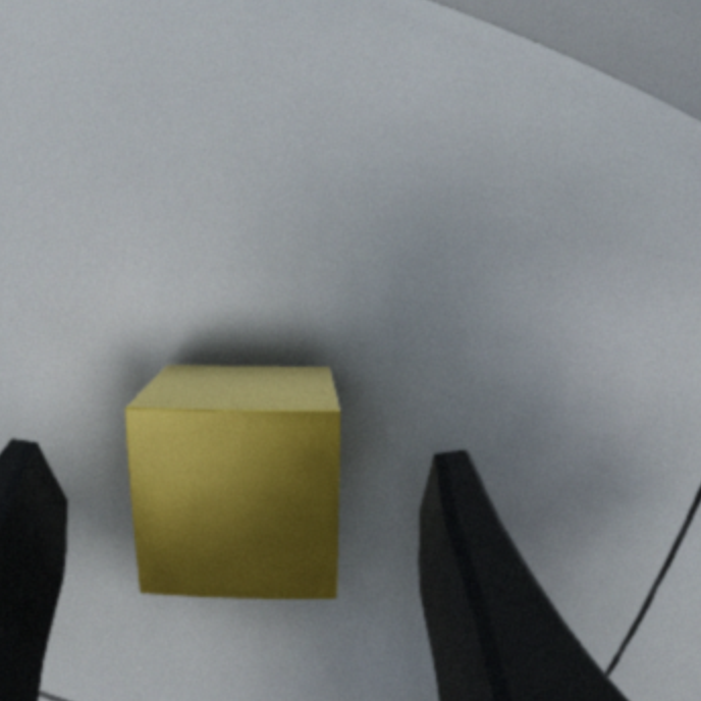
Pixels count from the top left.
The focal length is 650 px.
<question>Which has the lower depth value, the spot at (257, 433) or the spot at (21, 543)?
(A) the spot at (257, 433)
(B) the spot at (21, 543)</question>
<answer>(B) the spot at (21, 543)</answer>
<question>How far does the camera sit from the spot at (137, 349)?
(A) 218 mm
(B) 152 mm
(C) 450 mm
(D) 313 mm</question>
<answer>(B) 152 mm</answer>
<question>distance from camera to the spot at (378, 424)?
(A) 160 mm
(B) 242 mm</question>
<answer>(A) 160 mm</answer>
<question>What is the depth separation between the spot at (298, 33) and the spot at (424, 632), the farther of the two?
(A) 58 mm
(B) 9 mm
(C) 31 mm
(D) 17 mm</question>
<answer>(C) 31 mm</answer>
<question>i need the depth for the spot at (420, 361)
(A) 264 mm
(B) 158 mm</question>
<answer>(B) 158 mm</answer>
